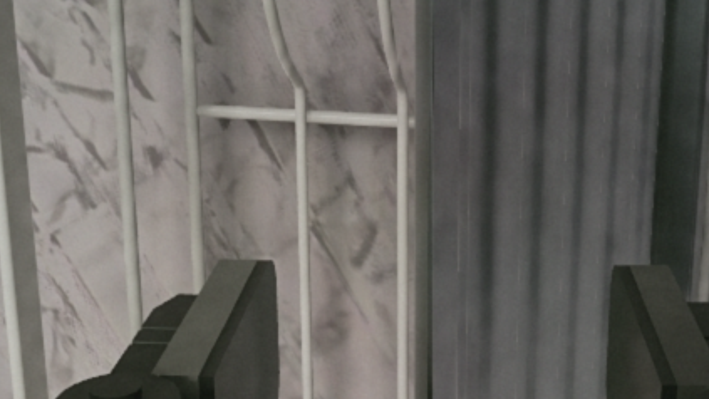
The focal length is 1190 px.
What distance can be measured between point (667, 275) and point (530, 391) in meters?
0.090

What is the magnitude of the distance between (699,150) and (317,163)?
11.2 centimetres

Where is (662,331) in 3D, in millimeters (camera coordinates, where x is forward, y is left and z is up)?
(131, -34, -15)

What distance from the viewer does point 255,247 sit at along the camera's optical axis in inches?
14.24

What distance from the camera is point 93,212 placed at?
0.373 m

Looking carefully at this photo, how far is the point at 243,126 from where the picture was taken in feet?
1.150

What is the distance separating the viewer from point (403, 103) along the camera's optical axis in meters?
0.312

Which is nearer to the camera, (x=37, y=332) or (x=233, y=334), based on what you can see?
(x=233, y=334)

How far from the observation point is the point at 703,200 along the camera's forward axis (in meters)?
0.298

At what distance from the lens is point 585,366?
25.9 cm

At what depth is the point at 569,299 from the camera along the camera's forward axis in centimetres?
24.6

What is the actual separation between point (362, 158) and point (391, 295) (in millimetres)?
43

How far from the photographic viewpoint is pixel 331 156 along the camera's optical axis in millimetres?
346

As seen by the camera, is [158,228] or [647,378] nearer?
[647,378]

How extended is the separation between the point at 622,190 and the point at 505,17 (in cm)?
8.3

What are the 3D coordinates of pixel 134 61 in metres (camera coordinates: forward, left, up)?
(0.353, 0.065, 0.041)

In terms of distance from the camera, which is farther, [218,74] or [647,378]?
[218,74]
